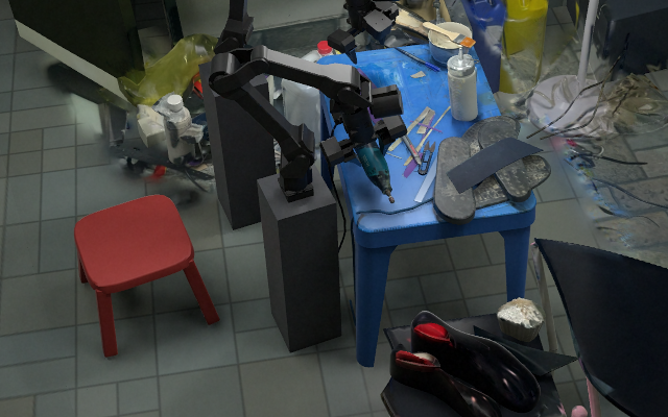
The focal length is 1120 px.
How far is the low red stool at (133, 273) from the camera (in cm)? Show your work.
True size ≈ 25.5 cm
Opposite edges: (91, 287), (193, 255)
Apparent size = √((193 - 91)² + (287 - 255)²) = 107 px
Depth = focal length · true size / apparent size = 1120 · 25.5 / 107 = 266.9 cm
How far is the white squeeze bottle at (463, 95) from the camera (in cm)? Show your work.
True size ≈ 6.3 cm
Opposite edges: (450, 96), (476, 95)
Apparent size = √((476 - 450)² + (96 - 95)²) = 26 px
Depth = focal length · true size / apparent size = 1120 · 6.3 / 26 = 271.4 cm
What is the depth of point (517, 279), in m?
2.623
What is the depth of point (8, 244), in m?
3.097
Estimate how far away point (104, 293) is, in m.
2.684
